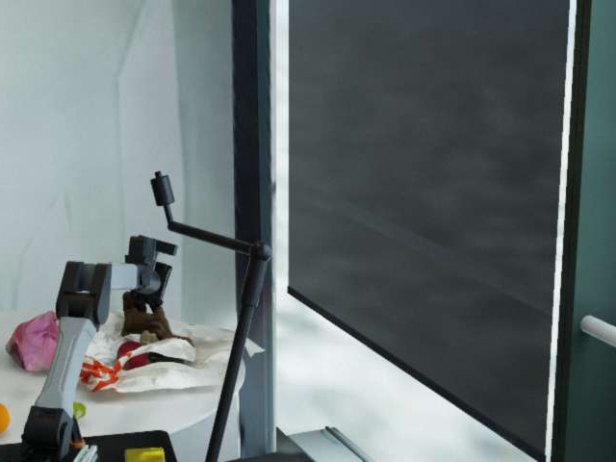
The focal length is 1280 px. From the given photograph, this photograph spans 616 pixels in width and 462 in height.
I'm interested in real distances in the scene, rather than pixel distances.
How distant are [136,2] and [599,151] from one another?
65.60 inches

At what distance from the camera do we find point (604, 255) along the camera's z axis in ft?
9.517

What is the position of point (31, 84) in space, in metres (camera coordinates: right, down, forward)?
(-0.825, -0.438, 3.808)

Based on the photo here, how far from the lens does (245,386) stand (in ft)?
14.287

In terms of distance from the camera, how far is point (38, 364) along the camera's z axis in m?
3.004

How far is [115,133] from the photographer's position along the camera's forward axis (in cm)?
395.8

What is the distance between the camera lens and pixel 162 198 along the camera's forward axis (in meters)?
2.394

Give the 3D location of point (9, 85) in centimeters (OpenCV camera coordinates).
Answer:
(-88.5, -43.2, 377.9)

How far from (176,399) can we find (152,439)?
340 millimetres

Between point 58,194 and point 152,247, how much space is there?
1.146 metres

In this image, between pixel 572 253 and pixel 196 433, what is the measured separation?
1.847 meters

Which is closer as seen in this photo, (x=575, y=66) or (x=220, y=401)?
(x=220, y=401)

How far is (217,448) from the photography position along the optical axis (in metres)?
2.224

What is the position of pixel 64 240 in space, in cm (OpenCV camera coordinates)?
(-75.4, 2.8, 396.1)

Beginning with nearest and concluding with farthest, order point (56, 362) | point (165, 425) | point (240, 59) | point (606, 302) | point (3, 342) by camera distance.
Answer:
point (56, 362), point (165, 425), point (606, 302), point (3, 342), point (240, 59)

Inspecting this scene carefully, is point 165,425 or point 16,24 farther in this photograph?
point 16,24

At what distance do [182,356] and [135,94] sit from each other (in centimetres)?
130.0

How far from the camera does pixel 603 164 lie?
111.89 inches

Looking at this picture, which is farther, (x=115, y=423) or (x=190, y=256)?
(x=190, y=256)

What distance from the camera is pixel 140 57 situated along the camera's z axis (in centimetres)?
393.8

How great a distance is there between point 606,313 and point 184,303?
5.454 feet

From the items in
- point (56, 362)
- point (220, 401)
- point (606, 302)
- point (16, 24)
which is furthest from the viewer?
point (16, 24)

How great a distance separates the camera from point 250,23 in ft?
13.363
